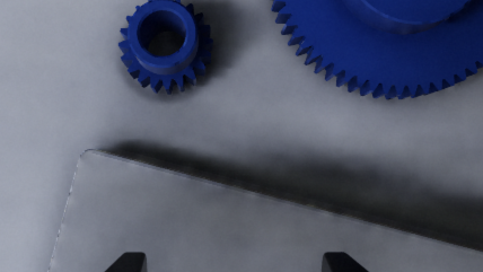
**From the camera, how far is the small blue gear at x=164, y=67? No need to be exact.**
approximately 14 cm

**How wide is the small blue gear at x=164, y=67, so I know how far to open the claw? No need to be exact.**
approximately 2 cm

